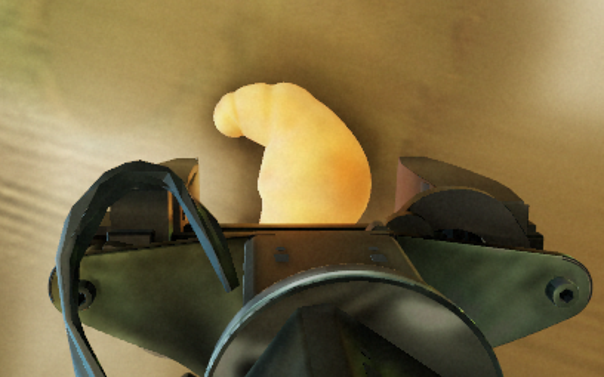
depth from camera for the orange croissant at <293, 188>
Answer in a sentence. I'd say 20.9 centimetres.
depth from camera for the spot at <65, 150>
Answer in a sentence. I'd say 22.7 centimetres.
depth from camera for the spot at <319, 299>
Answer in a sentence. I'd say 8.8 centimetres.
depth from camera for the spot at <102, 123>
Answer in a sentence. I'd say 22.6 centimetres.
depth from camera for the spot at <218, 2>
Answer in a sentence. I'd say 22.0 centimetres.
